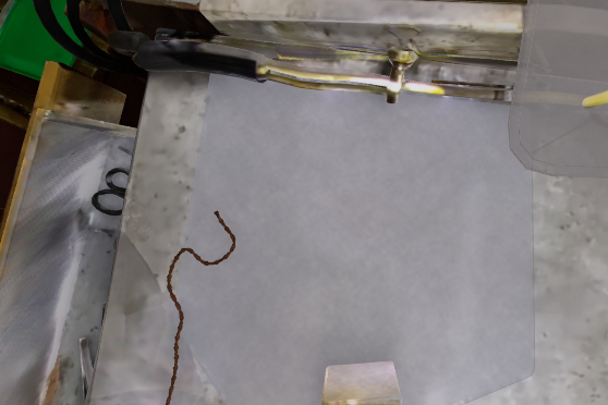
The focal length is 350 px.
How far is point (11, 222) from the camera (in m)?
0.356
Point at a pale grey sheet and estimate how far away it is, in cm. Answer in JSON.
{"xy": [446, 290], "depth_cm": 19.9}
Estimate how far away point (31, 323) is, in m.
0.397
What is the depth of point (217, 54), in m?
0.192
